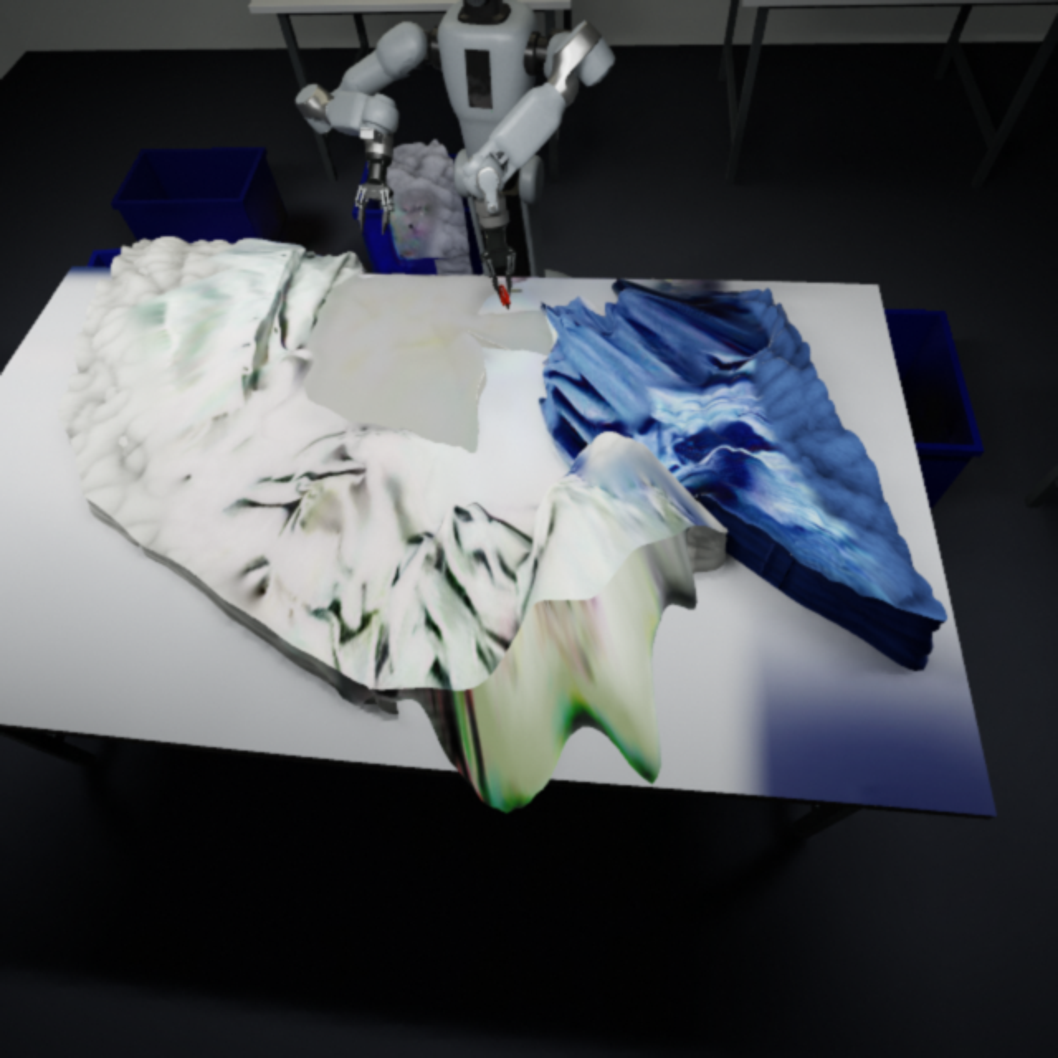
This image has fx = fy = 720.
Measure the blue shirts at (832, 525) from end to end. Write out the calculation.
Real size: about 63.1 cm
Endpoints: (684, 427), (932, 592)
Size in pixels = sqrt((932 - 684)^2 + (592 - 427)^2) = 298 px
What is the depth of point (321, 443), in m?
1.809
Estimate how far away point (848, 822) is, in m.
2.098
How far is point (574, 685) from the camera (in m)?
1.293
